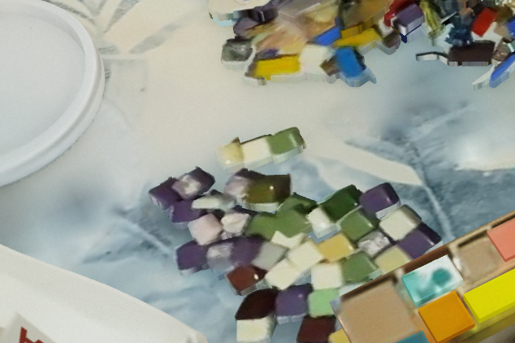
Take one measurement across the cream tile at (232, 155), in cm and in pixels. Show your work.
Physical size: about 1.1 cm
Edges: (218, 162), (241, 151)
Size in the image = sqrt((241 - 218)^2 + (162 - 151)^2) = 25 px
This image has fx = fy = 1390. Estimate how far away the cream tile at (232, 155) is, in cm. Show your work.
Depth = focal length * physical size / size in the image = 1390 * 1.1 / 25 = 61.2 cm
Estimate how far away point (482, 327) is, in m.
0.45
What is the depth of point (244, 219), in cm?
59.2
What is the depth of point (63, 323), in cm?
49.6
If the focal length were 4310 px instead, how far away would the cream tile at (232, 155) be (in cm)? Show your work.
Depth = focal length * physical size / size in the image = 4310 * 1.1 / 25 = 189.6 cm
